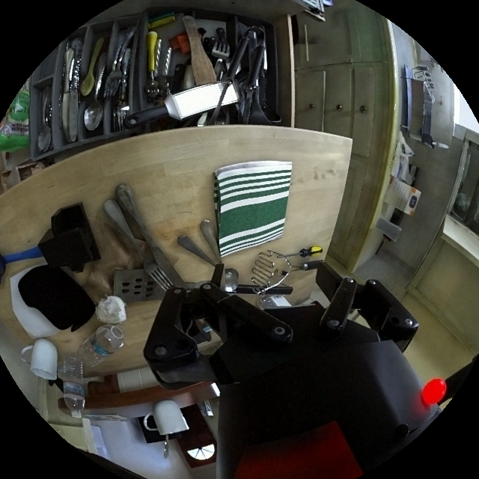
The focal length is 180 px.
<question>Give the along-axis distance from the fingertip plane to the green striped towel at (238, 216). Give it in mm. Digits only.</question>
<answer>169</answer>
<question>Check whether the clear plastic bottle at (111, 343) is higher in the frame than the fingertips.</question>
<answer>nope</answer>
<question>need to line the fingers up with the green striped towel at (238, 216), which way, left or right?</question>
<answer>left</answer>
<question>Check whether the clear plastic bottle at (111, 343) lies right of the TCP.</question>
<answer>nope</answer>
